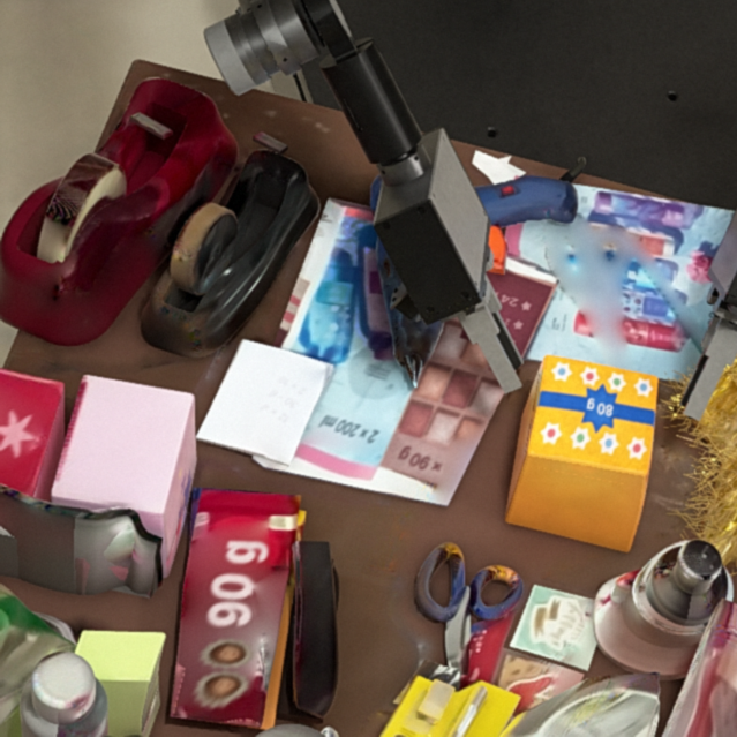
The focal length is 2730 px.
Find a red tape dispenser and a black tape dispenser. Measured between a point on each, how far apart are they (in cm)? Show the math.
Red tape dispenser: at (132, 230), depth ≈ 207.3 cm
Black tape dispenser: at (240, 269), depth ≈ 207.1 cm
Gap in the image plane ≈ 8.8 cm
Depth gap = 207.3 − 207.1 = 0.2 cm
Distance = √(gap in the image plane² + depth gap²) = √(8.8² + 0.2²) = 8.8 cm
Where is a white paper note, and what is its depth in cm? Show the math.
Position in the image: (275, 400)
Opposite edges: (222, 382), (307, 421)
Apparent span = √((307 − 222)² + (421 − 382)²) = 94 px
True span ≈ 7.3 cm
Distance = focal length × true span ÷ apparent span = 2730 × 7.3 ÷ 94 = 212.0 cm
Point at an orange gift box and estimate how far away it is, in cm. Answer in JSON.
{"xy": [583, 518], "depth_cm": 202.5}
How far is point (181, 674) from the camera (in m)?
1.93
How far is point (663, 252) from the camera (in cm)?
218.9
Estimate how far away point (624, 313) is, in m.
2.15
